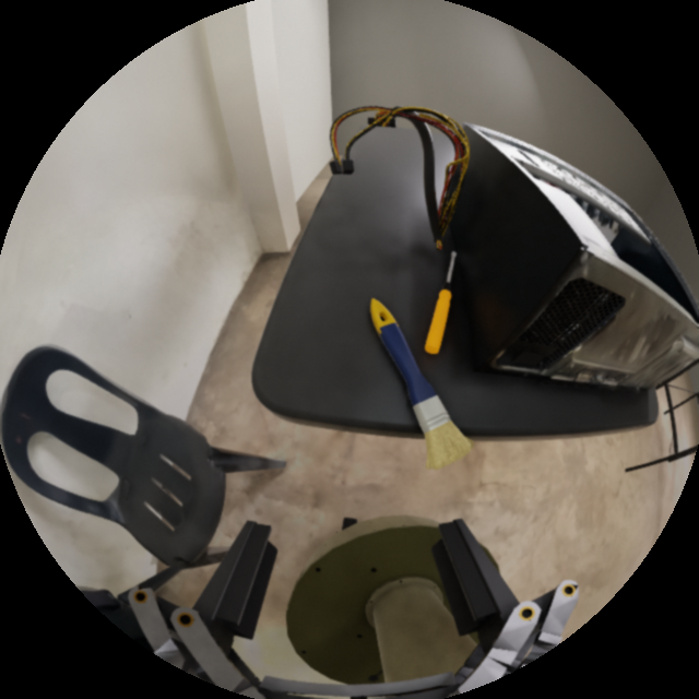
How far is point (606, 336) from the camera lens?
142 mm

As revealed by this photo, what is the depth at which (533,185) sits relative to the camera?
12.5 centimetres

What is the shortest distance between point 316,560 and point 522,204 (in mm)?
710

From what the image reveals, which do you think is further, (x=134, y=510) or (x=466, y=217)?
(x=134, y=510)

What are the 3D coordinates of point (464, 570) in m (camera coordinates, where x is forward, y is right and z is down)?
(0.062, 0.044, 0.085)

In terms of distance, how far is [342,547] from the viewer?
450 millimetres

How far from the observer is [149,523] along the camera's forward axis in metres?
0.388

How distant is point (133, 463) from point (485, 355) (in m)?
0.868

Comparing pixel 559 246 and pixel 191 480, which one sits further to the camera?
pixel 191 480

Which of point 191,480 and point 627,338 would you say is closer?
point 627,338

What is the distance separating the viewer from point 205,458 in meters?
0.481

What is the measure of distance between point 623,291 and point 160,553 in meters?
0.910

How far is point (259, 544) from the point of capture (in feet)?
0.258

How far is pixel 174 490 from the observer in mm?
449

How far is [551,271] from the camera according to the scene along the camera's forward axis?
0.120 metres

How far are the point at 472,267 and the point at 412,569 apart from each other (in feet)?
2.094

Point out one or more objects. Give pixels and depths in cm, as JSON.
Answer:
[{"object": "computer case", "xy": [522, 265], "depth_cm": 15.6}, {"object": "yellow screwdriver", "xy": [433, 336], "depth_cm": 24.4}, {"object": "black plastic chair", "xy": [82, 436], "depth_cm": 35.6}]

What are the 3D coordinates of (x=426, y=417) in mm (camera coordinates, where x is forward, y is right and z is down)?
(208, 68, 60)
